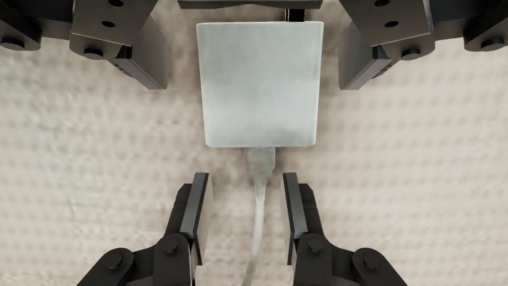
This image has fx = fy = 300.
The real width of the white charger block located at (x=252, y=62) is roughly 0.048 m.
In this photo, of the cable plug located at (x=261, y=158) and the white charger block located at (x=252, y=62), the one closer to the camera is the white charger block.
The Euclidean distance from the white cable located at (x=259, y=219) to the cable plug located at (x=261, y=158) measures 0.034 m.
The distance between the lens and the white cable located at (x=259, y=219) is 0.156 m.
